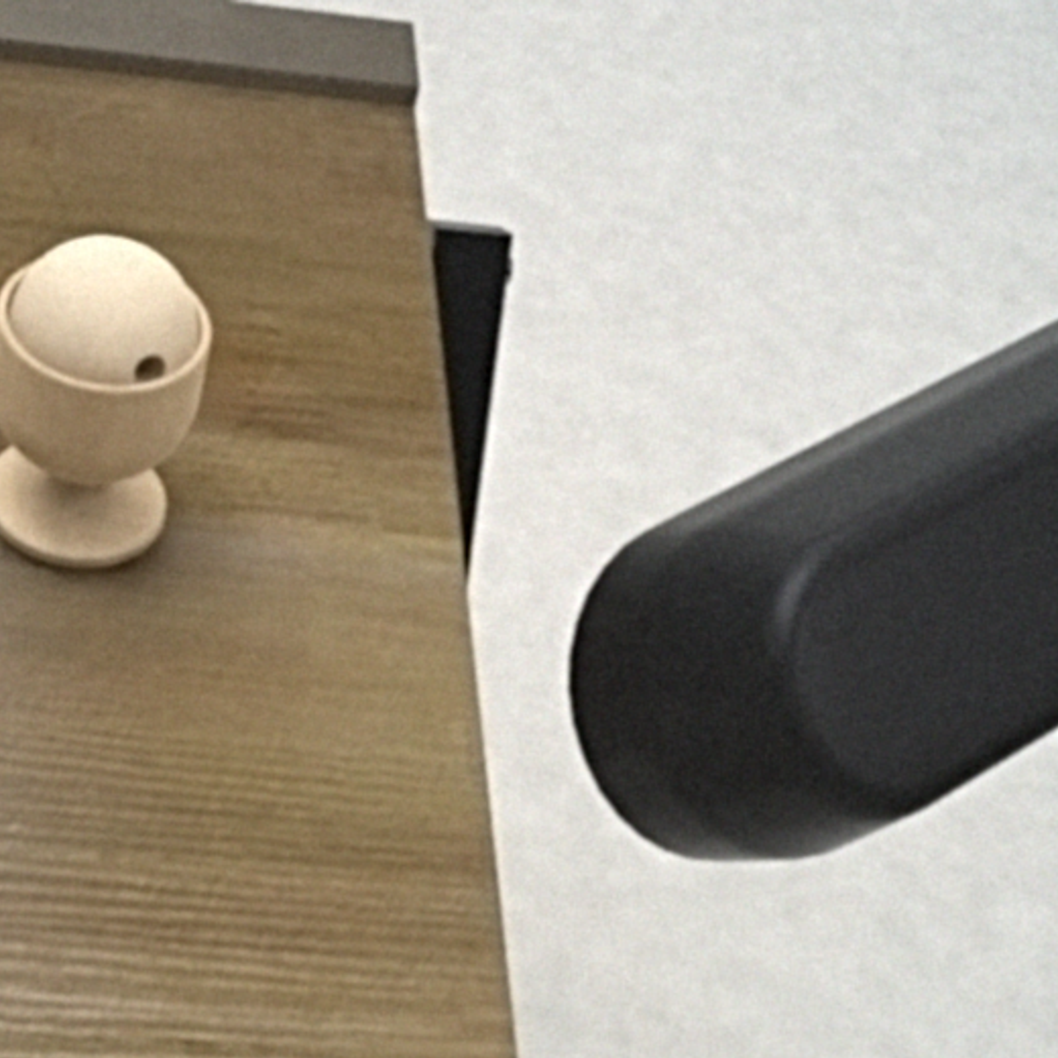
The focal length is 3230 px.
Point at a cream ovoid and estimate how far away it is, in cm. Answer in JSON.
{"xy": [119, 283], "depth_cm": 70.1}
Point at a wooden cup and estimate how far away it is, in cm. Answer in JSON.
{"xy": [100, 434], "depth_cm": 70.9}
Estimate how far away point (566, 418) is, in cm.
192.6
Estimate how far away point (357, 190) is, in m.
0.864
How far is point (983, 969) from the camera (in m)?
1.679
